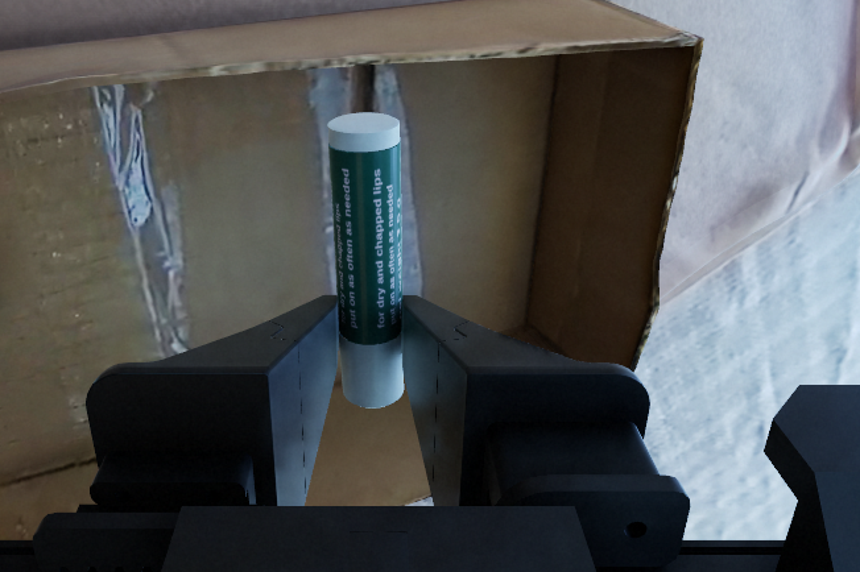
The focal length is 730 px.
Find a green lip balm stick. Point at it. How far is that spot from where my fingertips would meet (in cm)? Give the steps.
Where the fingertips would meet: pixel (375, 308), depth ≈ 18.7 cm
Green lip balm stick: pixel (377, 182), depth ≈ 16.0 cm
Forward = object depth − fingertip depth = 16.0 − 18.7 = -2.7 cm
Right of the fingertips ≈ 0.0 cm
Down from the fingertips ≈ -3.0 cm
Distance = √(forward² + right² + down²) = √((-2.7)² + 0.0² + (-3.0)²) = 4.0 cm
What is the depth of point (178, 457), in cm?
11.7
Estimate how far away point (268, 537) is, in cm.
8.5
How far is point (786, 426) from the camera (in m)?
0.100
